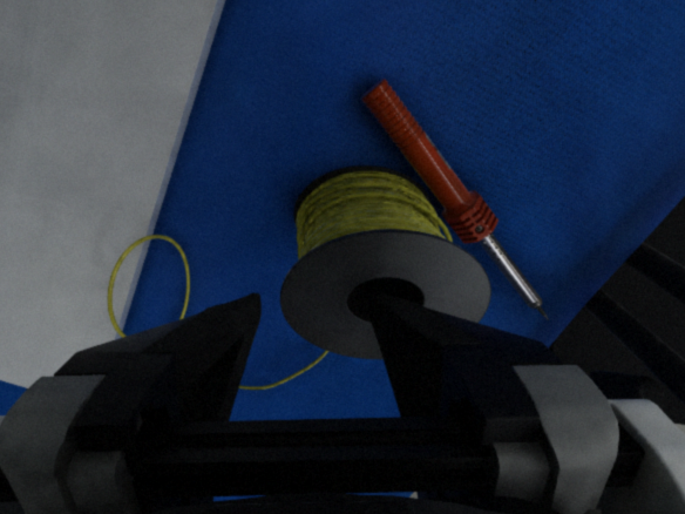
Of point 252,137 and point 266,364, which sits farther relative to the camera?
point 266,364

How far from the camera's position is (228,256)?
262 mm

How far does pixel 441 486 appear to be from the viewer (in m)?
0.082

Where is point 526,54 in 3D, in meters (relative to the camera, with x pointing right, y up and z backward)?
(0.101, 0.113, -0.211)

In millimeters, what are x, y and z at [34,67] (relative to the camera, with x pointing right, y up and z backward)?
(-161, 99, -183)

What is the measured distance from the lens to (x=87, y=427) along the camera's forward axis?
0.231 feet

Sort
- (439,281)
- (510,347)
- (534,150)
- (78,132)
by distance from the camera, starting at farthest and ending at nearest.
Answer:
(534,150)
(78,132)
(439,281)
(510,347)

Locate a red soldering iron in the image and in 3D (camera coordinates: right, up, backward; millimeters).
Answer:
(453, 197), at (65, 36, -229)

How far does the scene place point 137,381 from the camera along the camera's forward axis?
0.080 m

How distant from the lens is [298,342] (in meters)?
0.303

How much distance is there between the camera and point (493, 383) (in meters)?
0.082

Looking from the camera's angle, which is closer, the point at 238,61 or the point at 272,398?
the point at 238,61

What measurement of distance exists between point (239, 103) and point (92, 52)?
0.254 feet

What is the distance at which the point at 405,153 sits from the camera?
219 mm

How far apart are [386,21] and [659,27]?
0.486ft

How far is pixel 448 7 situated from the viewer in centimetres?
19.6

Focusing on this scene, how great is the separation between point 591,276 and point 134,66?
1.062ft
